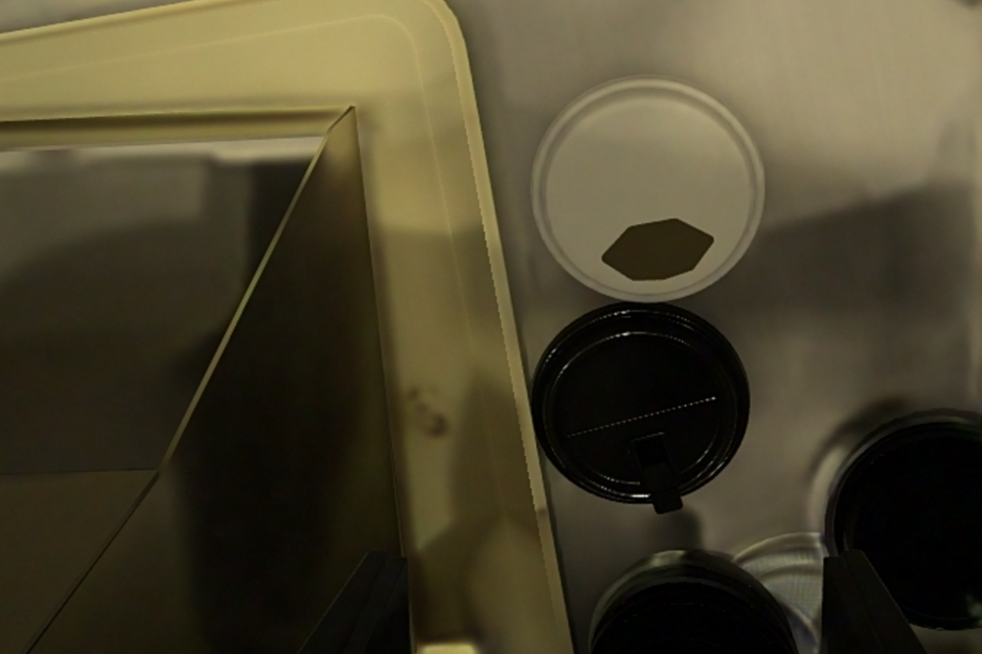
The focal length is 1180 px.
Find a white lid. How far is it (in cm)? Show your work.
Location: (647, 198)
Edge pixels: (530, 188), (764, 188)
Size in pixels = 764 − 530 = 234 px
True size ≈ 9.0 cm
Distance = focal length × true size ÷ size in pixels = 1180 × 9.0 ÷ 234 = 45.4 cm
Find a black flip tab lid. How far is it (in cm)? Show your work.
Location: (599, 377)
Edge pixels: (536, 367), (744, 437)
Size in pixels = √((744 − 536)² + (437 − 367)²) = 219 px
True size ≈ 9.0 cm
Distance = focal length × true size ÷ size in pixels = 1180 × 9.0 ÷ 219 = 48.5 cm
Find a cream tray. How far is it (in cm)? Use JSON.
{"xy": [430, 318], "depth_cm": 46.3}
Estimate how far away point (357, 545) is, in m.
0.420
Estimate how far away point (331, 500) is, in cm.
38.7
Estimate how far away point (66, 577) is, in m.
0.214
